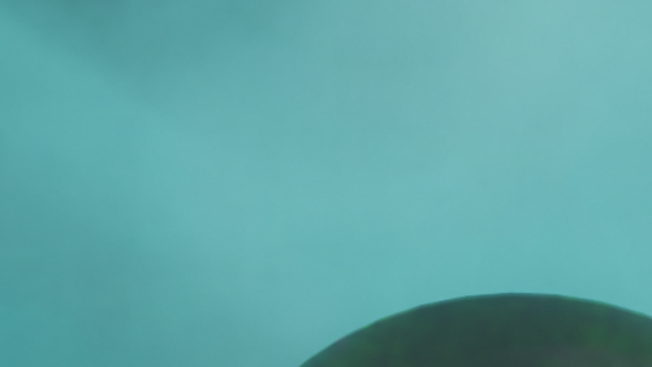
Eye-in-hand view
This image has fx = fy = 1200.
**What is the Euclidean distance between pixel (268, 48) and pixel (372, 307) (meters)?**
0.039 m.

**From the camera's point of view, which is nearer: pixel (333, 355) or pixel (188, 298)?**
Pixel (333, 355).

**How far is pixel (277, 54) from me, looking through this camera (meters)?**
0.153 m.

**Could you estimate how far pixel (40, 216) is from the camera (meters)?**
0.166 m.

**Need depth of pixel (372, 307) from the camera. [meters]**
0.165 m.

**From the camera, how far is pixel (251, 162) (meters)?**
0.159 m.

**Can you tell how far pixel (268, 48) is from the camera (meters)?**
0.152 m.

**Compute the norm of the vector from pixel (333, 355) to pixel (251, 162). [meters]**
0.077 m.

